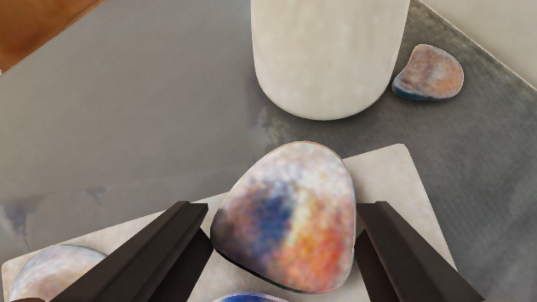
How far apart are the jaw tips and the flat pinkish ornament at (441, 82)? (in millimetres) -> 214 mm
